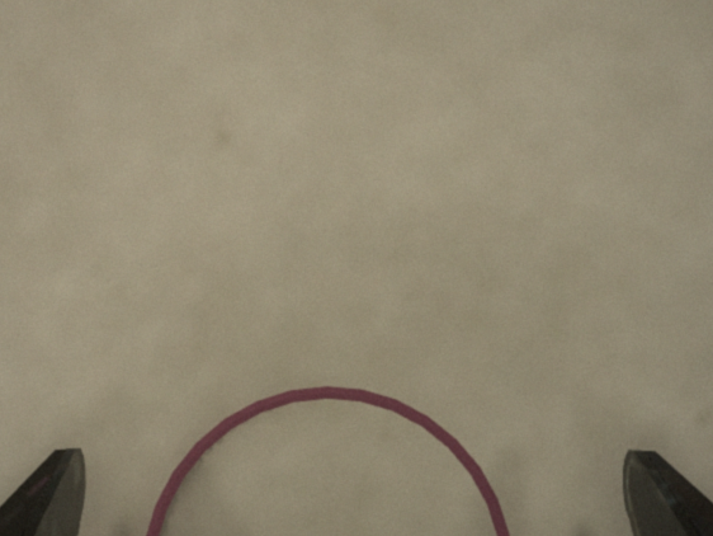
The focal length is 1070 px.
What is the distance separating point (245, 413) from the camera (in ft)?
0.51

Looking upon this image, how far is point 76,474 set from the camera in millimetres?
122

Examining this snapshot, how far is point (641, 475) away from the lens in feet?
0.40

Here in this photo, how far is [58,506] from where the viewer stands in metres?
0.11

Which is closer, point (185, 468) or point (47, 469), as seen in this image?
point (47, 469)

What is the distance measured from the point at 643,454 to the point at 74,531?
0.213 ft

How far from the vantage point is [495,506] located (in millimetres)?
157

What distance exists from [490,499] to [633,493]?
36 millimetres

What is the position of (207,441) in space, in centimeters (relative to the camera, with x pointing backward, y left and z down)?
(-15.5, 2.2, 2.5)

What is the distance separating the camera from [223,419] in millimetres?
156

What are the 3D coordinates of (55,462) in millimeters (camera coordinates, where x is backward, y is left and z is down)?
(-118, 33, 22)

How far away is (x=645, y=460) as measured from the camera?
122 millimetres

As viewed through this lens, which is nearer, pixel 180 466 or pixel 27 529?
pixel 27 529

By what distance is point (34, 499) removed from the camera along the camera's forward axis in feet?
0.36

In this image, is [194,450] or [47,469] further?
[194,450]
